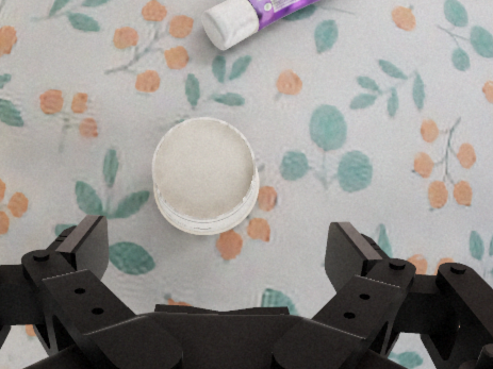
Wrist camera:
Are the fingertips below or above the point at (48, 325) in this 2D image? above
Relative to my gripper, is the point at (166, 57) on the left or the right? left
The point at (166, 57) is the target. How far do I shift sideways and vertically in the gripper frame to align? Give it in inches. 1.5 in to the left / 3.1 in up
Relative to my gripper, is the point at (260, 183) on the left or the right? right
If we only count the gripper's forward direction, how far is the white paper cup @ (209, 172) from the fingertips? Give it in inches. 2.0 in
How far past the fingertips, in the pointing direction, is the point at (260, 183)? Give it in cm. 12.8 cm
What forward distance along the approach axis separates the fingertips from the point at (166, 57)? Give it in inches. 6.4 in
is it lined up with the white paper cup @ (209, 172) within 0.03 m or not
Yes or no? yes
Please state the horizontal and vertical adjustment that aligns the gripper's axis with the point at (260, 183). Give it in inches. 1.3 in to the right / 0.5 in down
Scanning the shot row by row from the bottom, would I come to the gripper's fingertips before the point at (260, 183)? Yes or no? yes
